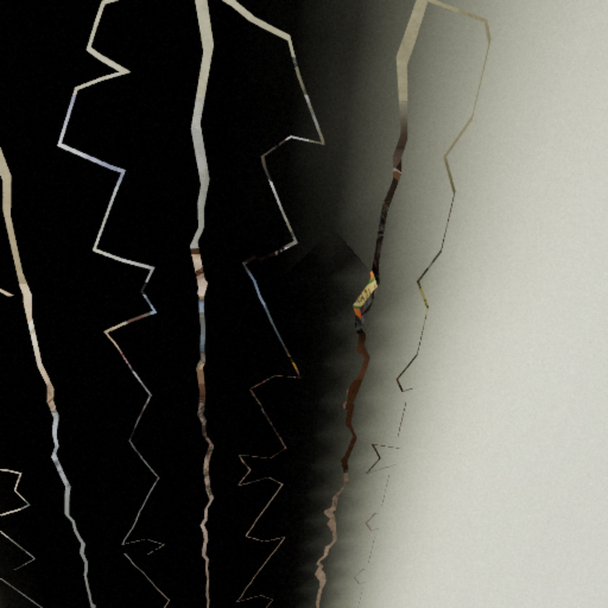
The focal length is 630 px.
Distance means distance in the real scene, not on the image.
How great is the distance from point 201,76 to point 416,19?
983 mm

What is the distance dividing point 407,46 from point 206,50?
2.972ft

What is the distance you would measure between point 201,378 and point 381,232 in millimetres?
1074

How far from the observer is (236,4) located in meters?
2.646

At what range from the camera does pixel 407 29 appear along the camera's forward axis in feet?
9.272

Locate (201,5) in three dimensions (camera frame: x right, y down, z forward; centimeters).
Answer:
(-42.5, -123.5, 262.5)

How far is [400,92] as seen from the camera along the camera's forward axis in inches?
117.73

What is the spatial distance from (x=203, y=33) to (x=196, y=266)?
1.068m

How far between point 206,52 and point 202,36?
69 mm

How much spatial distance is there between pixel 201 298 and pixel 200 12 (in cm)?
128.0

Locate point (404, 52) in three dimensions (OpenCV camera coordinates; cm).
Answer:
(45.6, -114.2, 288.5)

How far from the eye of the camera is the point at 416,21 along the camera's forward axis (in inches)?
110.79

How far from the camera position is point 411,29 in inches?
111.37

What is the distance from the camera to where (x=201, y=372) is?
2689 millimetres

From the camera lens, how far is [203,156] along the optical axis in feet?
7.096

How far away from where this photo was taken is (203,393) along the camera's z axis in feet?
9.282

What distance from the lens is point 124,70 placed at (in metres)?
2.722

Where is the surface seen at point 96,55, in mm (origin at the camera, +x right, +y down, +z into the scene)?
(-871, -1046, 2667)
